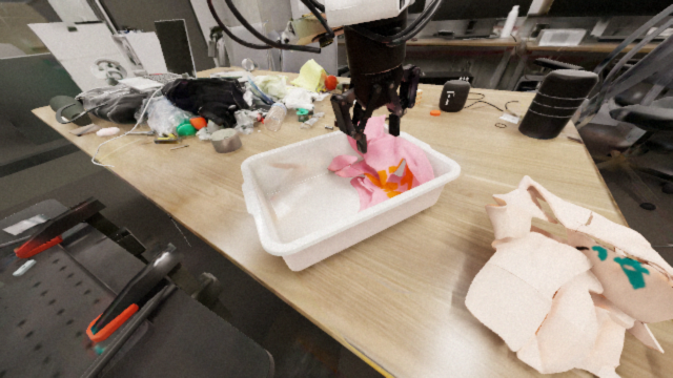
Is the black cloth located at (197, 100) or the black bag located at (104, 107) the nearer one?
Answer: The black cloth
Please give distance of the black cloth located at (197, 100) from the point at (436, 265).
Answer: 893 mm
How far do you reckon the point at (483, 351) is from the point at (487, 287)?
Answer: 75 mm
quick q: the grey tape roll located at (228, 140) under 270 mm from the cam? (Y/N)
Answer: N
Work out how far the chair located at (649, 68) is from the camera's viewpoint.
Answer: 1000 mm
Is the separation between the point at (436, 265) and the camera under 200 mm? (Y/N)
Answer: N
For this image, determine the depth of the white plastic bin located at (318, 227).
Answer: 392 mm
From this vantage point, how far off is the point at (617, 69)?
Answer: 1002 mm
